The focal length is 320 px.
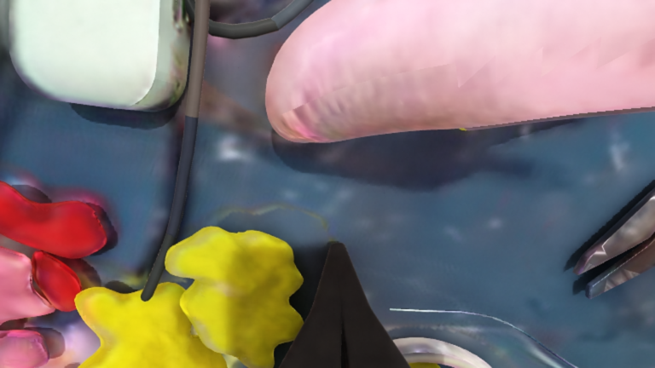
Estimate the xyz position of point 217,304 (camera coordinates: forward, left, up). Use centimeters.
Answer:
(11.9, 4.1, -4.5)

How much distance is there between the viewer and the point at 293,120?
66 mm

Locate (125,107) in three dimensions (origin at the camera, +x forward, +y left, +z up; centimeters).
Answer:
(9.4, 6.0, 2.3)

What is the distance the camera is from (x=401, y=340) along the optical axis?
12.8 centimetres

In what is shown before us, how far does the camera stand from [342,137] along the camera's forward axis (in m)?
0.066

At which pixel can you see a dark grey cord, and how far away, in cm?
(205, 27), 9.7 cm

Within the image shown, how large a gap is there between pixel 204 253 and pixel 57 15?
0.274 feet

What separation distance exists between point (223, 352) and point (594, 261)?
14.0 centimetres

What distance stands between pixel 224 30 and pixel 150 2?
0.022m

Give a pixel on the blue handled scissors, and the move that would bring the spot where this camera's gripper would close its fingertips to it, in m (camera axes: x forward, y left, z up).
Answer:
(621, 271), offset (-0.003, -0.102, -0.006)

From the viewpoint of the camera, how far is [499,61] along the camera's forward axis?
0.038 metres

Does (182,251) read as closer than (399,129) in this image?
No

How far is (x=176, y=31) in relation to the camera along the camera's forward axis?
9.8cm

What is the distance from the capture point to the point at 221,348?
0.396ft

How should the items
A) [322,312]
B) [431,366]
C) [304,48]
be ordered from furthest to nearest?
[431,366]
[322,312]
[304,48]

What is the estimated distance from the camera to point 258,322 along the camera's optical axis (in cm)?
11.7

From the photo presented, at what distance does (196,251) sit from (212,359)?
1.88 inches

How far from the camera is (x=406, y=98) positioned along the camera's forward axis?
0.049 metres

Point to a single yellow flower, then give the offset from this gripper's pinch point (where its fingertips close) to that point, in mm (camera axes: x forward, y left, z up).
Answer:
(252, 319), offset (0, 32, -25)

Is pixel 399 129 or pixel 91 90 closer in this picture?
pixel 399 129
